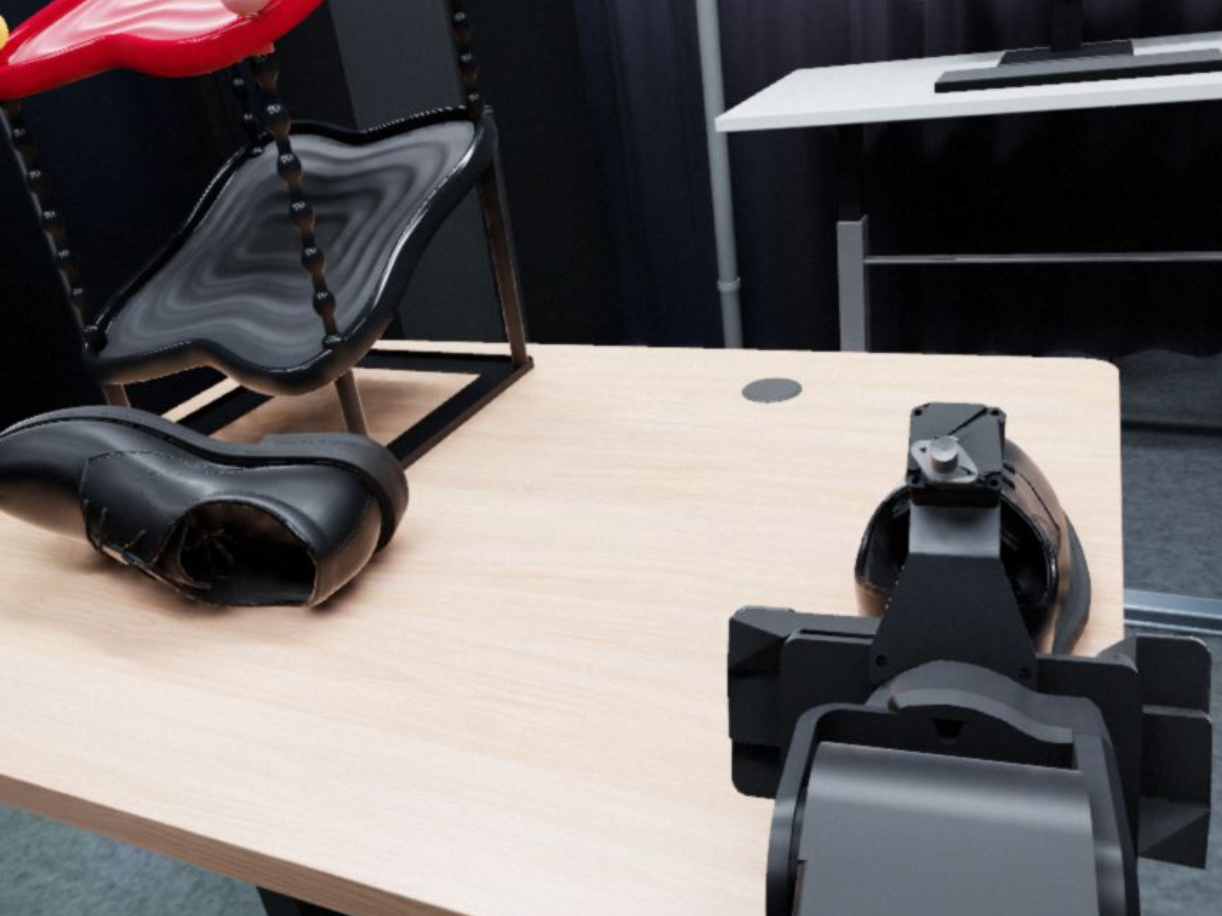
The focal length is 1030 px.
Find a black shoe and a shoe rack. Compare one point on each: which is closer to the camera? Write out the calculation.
Black shoe: at (182, 485), depth ≈ 59.5 cm
Shoe rack: at (323, 212), depth ≈ 84.1 cm
Depths: 59.5 < 84.1
Answer: black shoe
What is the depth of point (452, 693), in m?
0.526
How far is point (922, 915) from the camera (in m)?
0.202
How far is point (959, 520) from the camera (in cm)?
30.3
